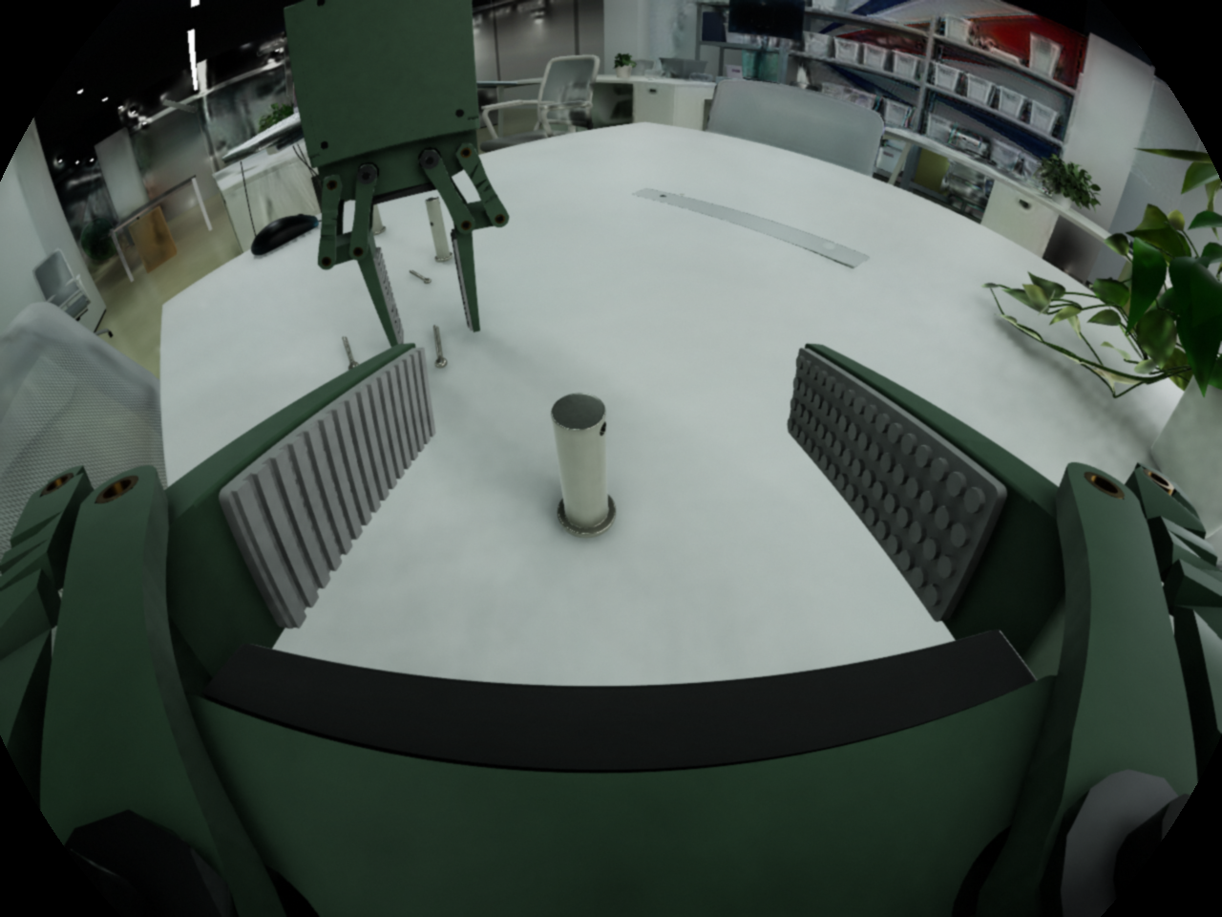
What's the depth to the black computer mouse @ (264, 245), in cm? Around 48.0 cm.
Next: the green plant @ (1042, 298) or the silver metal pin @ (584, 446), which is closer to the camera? That would be the silver metal pin.
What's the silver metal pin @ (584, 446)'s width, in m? Somewhere near 0.019 m.
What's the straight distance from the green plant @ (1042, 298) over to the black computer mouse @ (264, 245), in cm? Approximately 94.3 cm.
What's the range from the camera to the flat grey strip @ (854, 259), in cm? 41.1 cm or so.
